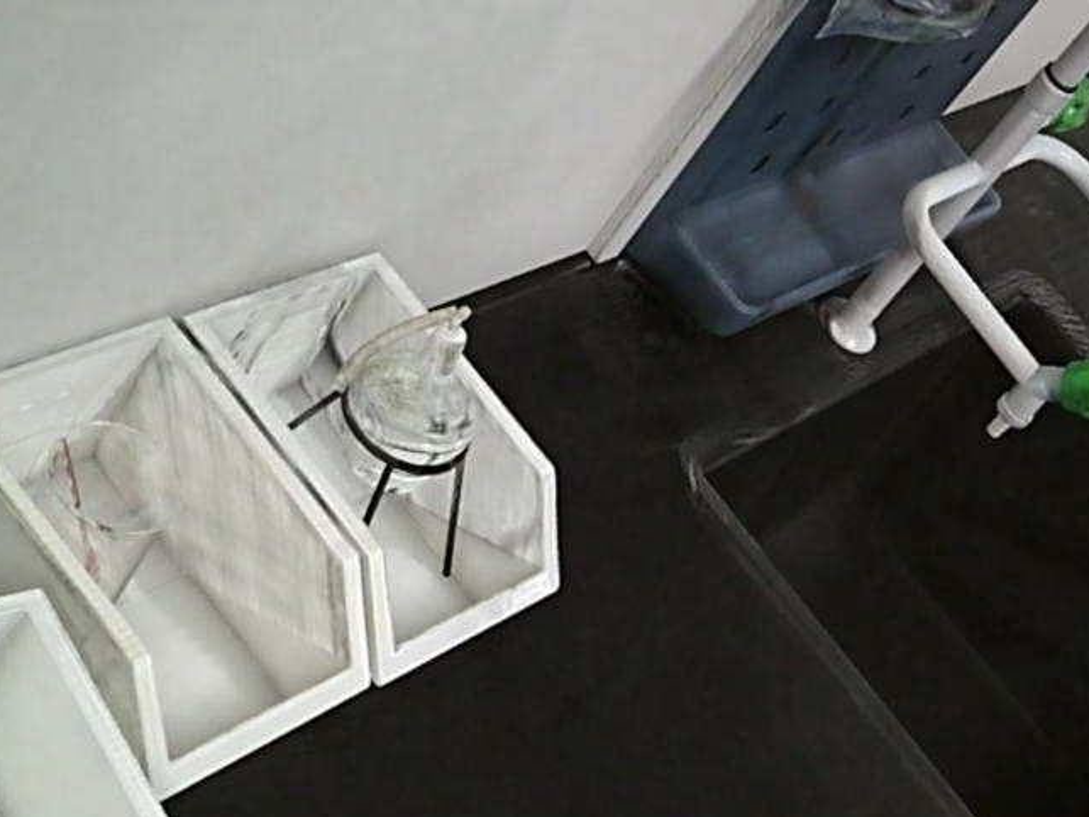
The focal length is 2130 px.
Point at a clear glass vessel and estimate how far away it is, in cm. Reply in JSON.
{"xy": [388, 400], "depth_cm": 118.0}
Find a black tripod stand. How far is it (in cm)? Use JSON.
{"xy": [332, 397], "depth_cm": 123.5}
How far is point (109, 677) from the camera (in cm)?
108.1
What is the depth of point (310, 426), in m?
1.347
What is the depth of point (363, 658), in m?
1.187
